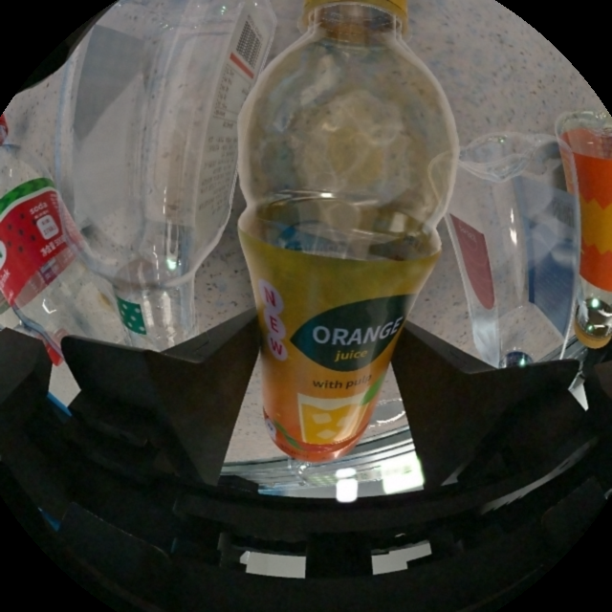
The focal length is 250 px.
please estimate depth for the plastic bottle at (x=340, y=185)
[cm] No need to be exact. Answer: 4
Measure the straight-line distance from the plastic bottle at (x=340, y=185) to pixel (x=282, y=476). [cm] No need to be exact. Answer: 43
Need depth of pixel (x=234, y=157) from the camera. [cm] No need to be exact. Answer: 8
